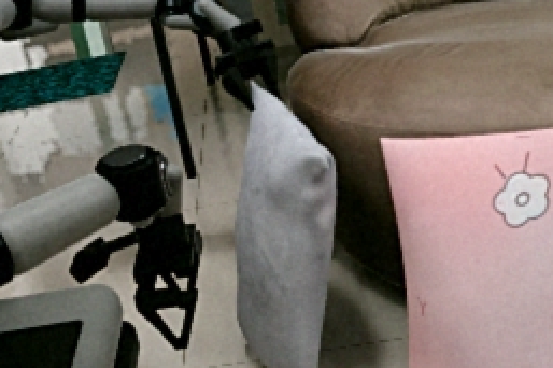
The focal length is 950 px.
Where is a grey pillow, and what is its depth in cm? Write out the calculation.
Position in the image: (280, 293)
Edges: (234, 236), (333, 247)
Apparent span = √((333 − 234)² + (247 − 236)²) = 100 px
Actual span ≈ 15.9 cm
Depth = focal length × actual span ÷ apparent span = 950 × 15.9 ÷ 100 = 151.1 cm
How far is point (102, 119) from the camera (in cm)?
287.2
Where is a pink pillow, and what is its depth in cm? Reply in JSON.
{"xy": [511, 349], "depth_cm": 123.3}
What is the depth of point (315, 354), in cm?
142.8
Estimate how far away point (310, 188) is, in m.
1.346
